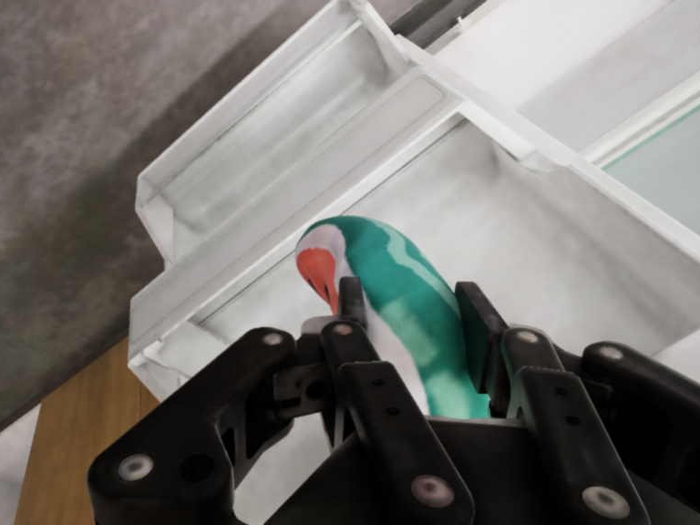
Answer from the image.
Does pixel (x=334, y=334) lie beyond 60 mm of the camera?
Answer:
Yep
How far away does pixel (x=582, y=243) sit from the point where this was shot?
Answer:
430 mm
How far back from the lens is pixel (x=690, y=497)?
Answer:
108 mm
